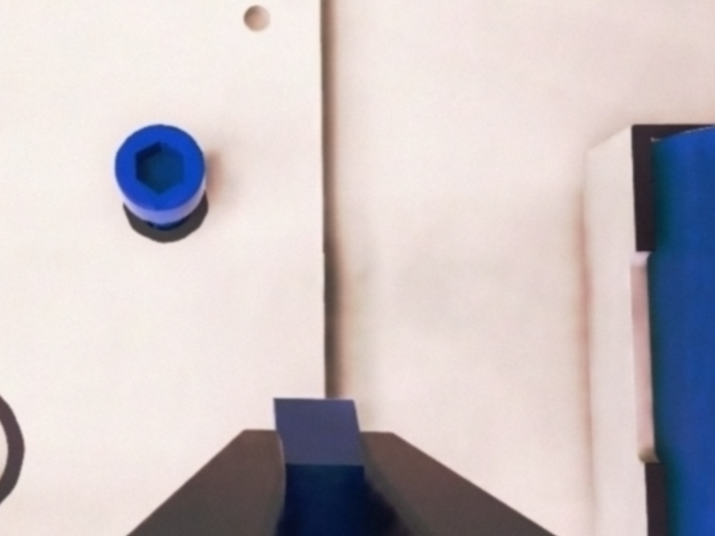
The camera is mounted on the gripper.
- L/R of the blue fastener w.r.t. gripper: left
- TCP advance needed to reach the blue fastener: 4.0 cm
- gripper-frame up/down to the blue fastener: 2.7 cm up
